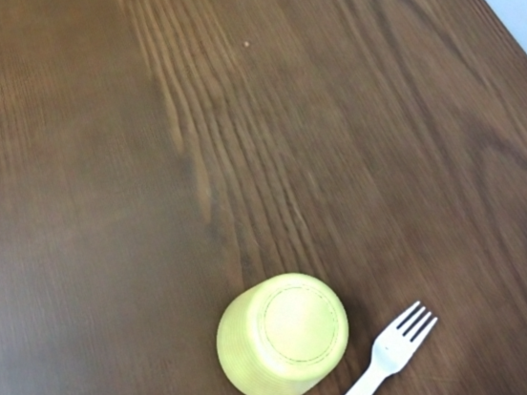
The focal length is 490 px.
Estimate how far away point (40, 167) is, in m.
0.376
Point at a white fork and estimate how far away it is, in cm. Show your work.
Pixel: (388, 360)
Edge pixels: (372, 347), (400, 369)
Span in the image = √((400 - 372)² + (369 - 347)²) = 36 px
Real span ≈ 2.3 cm
Distance from the camera = focal length × real span / span in the image = 490 × 2.3 / 36 = 31.3 cm
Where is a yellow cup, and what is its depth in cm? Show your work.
Pixel: (271, 322)
Edge pixels: (250, 289), (314, 385)
Span in the image = √((314 - 250)² + (385 - 289)²) = 115 px
Real span ≈ 6.1 cm
Distance from the camera = focal length × real span / span in the image = 490 × 6.1 / 115 = 26.0 cm
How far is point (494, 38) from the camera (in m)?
0.481
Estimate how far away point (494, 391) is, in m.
0.340
